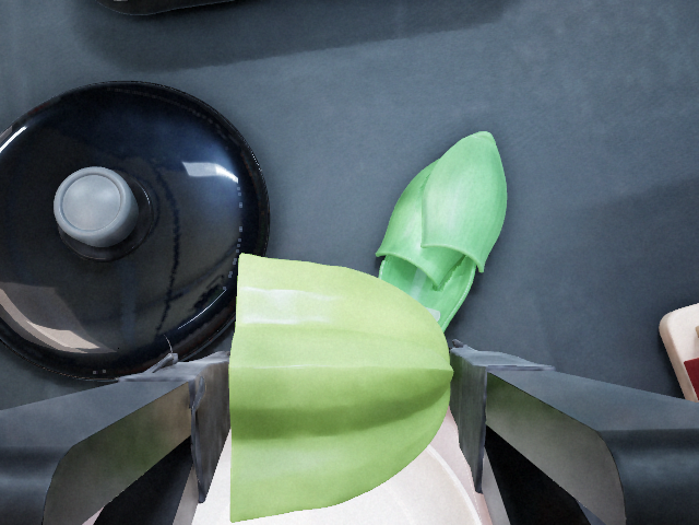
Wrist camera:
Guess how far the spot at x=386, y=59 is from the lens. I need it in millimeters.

295 mm.

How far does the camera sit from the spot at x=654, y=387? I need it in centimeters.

26.4 cm.

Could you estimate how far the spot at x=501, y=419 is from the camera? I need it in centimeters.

11.8 cm.

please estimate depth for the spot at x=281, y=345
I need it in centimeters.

12.2 cm.

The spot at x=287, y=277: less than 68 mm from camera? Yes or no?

No.

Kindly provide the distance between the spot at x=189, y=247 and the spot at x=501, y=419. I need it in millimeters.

168 mm.

